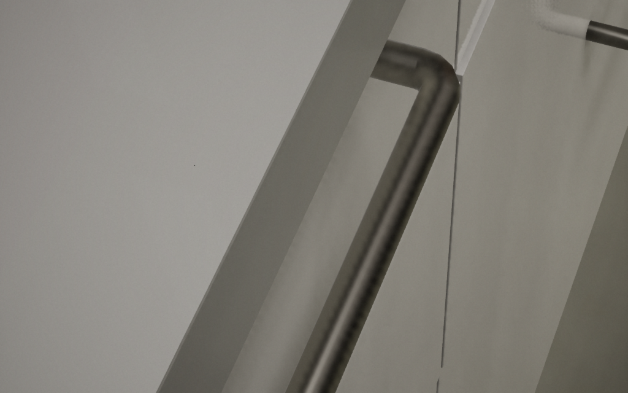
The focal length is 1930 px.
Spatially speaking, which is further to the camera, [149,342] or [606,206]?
[606,206]

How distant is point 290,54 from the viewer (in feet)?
1.262

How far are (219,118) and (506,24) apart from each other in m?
0.404

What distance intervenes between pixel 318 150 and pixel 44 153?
6.2 cm

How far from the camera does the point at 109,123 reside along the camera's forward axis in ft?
1.225

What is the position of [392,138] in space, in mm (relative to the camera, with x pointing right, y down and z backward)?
(25, -19, -619)

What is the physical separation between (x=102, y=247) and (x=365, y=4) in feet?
0.290

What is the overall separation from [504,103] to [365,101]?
0.254 meters

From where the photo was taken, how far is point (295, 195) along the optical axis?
1.288 ft

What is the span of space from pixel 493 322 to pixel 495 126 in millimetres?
198

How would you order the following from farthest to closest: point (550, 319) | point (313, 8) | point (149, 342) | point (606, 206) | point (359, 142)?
point (606, 206)
point (550, 319)
point (359, 142)
point (313, 8)
point (149, 342)

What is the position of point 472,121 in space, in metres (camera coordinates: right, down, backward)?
(0.061, -0.029, -0.744)

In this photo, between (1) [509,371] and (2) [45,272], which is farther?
(1) [509,371]

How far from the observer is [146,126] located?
1.223 feet

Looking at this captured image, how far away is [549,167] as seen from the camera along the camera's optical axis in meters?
1.035

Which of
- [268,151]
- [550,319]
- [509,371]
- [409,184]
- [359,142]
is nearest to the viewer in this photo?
[268,151]

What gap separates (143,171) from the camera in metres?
0.366

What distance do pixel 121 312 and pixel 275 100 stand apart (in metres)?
0.058

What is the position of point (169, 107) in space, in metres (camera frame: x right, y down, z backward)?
(-0.028, -0.017, -0.376)

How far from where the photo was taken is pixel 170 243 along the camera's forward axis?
35.5cm

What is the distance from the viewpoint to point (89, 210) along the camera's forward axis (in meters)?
0.360

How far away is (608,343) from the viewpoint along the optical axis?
1.451m

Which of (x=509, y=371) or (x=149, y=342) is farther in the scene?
(x=509, y=371)
